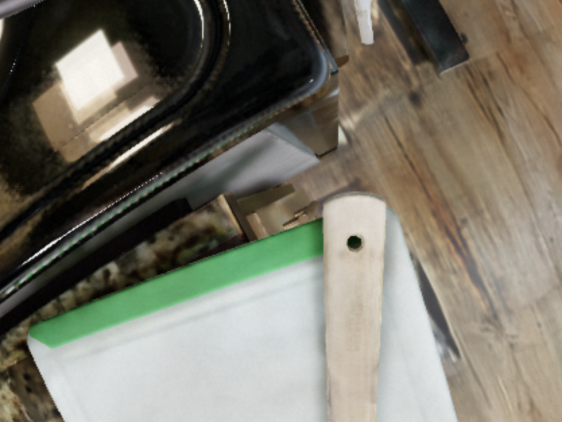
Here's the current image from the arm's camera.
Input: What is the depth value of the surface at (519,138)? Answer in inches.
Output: 39.6 inches, roughly.
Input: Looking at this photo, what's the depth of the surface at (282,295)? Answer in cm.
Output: That's 21.5 centimetres.
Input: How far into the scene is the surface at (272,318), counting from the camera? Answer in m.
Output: The camera is 0.216 metres from the surface at (272,318).
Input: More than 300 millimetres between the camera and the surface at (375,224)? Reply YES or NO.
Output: NO
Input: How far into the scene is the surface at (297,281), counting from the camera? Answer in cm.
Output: I'd estimate 21.4 centimetres.
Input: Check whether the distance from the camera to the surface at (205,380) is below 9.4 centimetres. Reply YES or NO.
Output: NO
